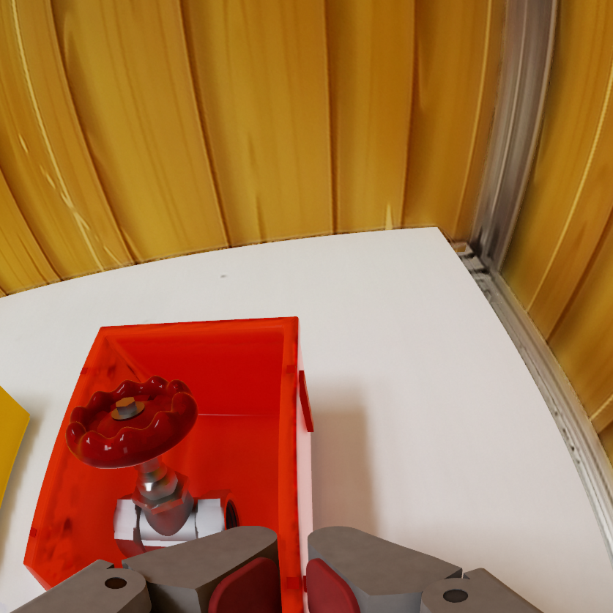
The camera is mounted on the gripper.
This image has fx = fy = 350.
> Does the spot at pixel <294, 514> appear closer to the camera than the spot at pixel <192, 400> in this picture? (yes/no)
Yes
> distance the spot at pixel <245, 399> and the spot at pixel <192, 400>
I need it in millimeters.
approx 78 mm
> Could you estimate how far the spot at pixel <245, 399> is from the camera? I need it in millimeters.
Its depth is about 211 mm.
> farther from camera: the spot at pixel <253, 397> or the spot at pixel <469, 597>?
That would be the spot at pixel <253, 397>.
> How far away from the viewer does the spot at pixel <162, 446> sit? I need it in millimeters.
Roughly 114 mm from the viewpoint.
